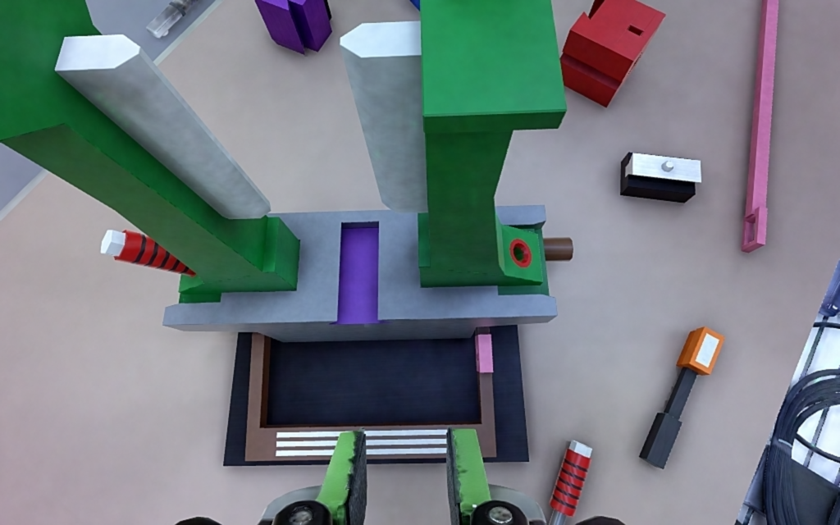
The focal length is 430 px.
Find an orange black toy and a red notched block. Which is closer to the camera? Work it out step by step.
Orange black toy: pixel (700, 361), depth ≈ 29.6 cm
Red notched block: pixel (604, 59), depth ≈ 34.6 cm
Depths: 29.6 < 34.6
Closer: orange black toy
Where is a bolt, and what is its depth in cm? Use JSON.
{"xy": [572, 458], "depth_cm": 28.2}
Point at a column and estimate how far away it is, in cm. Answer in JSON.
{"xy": [467, 86], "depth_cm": 7.3}
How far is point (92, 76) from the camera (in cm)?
10.0
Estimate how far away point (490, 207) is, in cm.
14.8
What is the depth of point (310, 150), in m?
0.382
